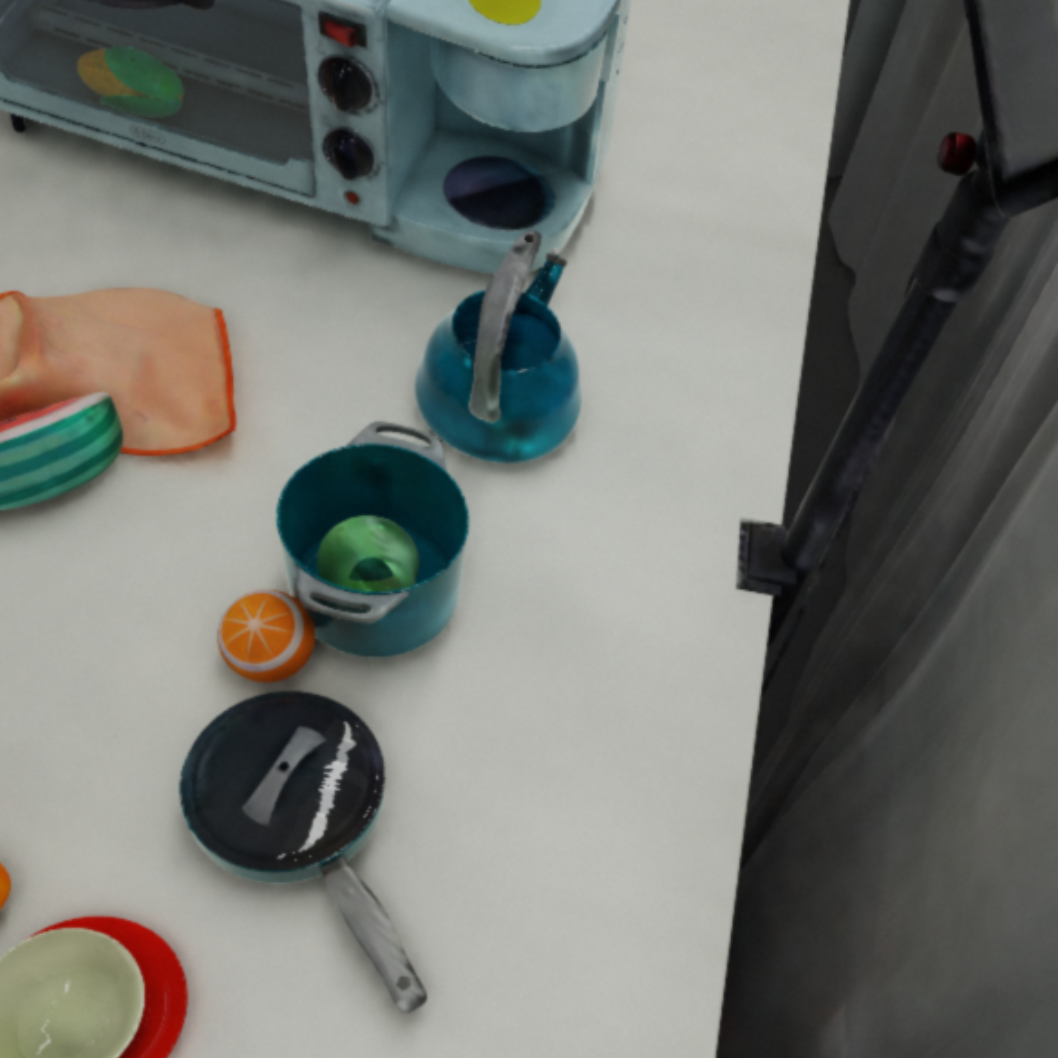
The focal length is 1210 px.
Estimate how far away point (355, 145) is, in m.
0.858
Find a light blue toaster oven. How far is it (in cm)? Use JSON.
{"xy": [360, 91], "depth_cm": 81.9}
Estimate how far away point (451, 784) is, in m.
0.750
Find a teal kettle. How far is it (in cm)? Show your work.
Pixel: (512, 348)
Edge pixels: (459, 305), (578, 419)
Size in pixels = √((578 - 459)² + (419 - 305)²) = 165 px
True size ≈ 11.5 cm
Distance = focal length · true size / size in pixels = 1210 · 11.5 / 165 = 84.3 cm
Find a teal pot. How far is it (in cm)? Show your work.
Pixel: (380, 465)
Edge pixels: (357, 436), (398, 654)
Size in pixels = √((398 - 357)² + (654 - 436)²) = 222 px
True size ≈ 13.9 cm
Distance = focal length · true size / size in pixels = 1210 · 13.9 / 222 = 75.8 cm
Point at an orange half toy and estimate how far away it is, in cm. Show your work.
Pixel: (263, 653)
Edge pixels: (217, 635), (314, 635)
Size in pixels = 314 - 217 = 97 px
True size ≈ 5.7 cm
Distance = focal length · true size / size in pixels = 1210 · 5.7 / 97 = 71.1 cm
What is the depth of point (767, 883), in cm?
105.8
